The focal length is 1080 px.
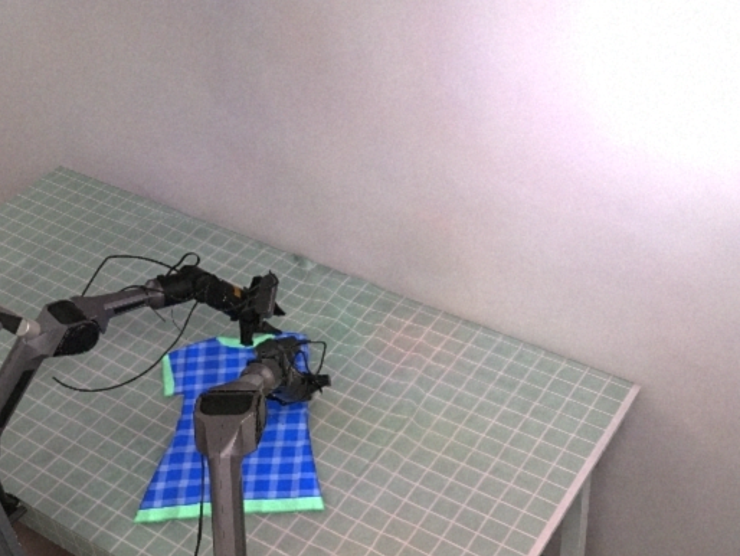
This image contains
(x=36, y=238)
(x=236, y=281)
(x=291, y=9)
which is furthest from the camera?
(x=36, y=238)

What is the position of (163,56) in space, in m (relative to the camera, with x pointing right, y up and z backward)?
(-0.435, 0.465, -2.285)

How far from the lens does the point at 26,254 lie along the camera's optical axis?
8.203 ft

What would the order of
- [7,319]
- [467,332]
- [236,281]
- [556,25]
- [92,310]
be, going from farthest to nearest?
[236,281] > [467,332] > [92,310] > [556,25] > [7,319]

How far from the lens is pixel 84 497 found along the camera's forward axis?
1929mm

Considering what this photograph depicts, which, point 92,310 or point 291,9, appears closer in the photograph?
point 92,310

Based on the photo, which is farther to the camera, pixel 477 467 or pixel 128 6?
pixel 128 6

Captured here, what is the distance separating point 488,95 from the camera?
1841 mm

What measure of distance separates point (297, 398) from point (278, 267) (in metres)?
0.51

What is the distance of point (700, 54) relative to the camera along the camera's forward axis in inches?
61.78

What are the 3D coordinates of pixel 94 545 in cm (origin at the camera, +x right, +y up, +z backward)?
(-47.2, -45.7, -185.4)

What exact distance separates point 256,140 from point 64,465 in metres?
0.76

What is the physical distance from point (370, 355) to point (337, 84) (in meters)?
0.53

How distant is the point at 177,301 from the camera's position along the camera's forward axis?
77.44 inches

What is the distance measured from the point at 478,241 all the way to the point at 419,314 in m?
0.25

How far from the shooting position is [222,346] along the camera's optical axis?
2.20 metres

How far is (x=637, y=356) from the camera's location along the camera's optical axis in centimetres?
199.4

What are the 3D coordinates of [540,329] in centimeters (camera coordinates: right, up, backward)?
(33.3, -10.0, -210.2)

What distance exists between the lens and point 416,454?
1.94 meters

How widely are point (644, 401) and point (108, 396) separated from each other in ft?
3.40

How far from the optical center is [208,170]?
2427 millimetres

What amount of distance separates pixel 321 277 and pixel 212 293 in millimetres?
397

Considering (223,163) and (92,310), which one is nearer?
(92,310)
